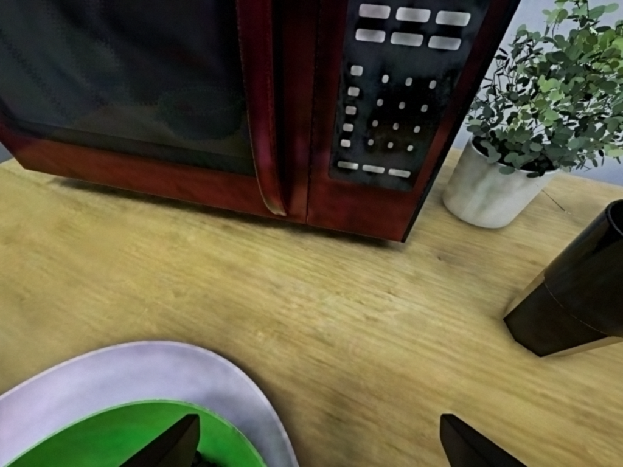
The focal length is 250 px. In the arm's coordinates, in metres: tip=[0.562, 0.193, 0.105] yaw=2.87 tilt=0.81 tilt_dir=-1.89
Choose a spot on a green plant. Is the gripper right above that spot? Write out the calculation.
Green plant: at (516, 172)
Going straight down, the gripper lands at: (308, 444)
Gap right in the image ≈ 0.218 m
Gap up in the image ≈ 0.220 m
Image right, in the arm's axes = (cos(yaw), sin(yaw)) = (cos(2.87), sin(2.87)) = (-0.963, 0.268)
Image up, in the arm's axes = (-sin(yaw), cos(yaw)) = (-0.268, -0.963)
Move = gap right · image right + gap up · image up = 0.218 · (-0.963, 0.268) + 0.220 · (-0.268, -0.963) = (-0.269, -0.153) m
New position = tip + move = (0.562, 0.193) + (-0.269, -0.153) = (0.293, 0.040) m
Distance to move = √((-0.269)² + (-0.153)²) = 0.309 m
Lined up (within 0.02 m)? 0.309 ≥ 0.02, so no
